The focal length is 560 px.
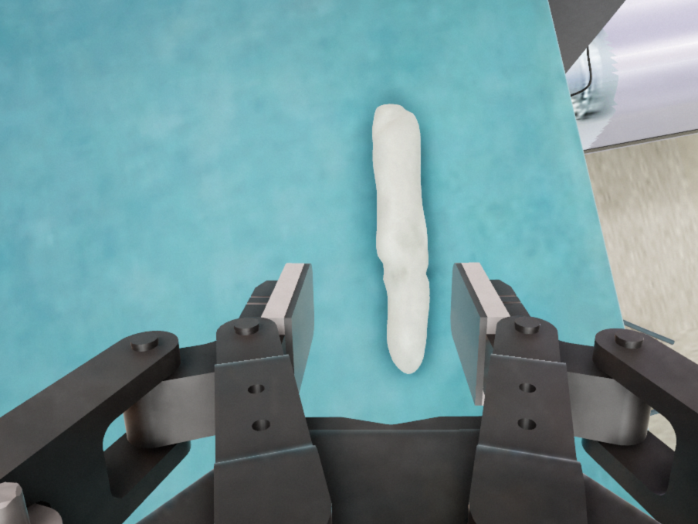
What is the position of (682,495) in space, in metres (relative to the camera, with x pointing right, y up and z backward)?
(0.054, -0.038, -0.090)

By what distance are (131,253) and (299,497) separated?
0.746 ft

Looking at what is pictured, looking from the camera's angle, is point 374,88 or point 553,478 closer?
point 553,478

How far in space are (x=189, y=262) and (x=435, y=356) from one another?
0.121 meters

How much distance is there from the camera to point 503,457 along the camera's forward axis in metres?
0.066

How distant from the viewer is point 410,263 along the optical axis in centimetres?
24.1

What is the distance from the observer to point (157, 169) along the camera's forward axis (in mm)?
269

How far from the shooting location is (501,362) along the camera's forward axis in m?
0.091

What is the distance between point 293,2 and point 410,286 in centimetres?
15.1

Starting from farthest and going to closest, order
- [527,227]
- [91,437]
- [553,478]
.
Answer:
[527,227] > [91,437] > [553,478]

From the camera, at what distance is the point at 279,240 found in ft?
0.864

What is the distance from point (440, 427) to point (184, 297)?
19.8 cm

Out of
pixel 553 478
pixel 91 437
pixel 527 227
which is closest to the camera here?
pixel 553 478

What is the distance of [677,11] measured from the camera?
61.9cm

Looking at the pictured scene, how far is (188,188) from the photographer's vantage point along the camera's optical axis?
0.877 ft

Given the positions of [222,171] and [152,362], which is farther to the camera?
[222,171]

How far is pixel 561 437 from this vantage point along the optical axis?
73 millimetres

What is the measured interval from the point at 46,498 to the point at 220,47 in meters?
0.234

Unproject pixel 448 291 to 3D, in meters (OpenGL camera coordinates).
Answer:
(0.046, -0.013, -0.258)

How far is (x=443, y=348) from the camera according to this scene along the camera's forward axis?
10.08 inches

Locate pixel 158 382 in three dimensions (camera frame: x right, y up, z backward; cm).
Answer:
(-3.5, -2.2, -10.5)

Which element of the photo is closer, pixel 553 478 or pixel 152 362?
pixel 553 478

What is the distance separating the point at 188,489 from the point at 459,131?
0.221 metres
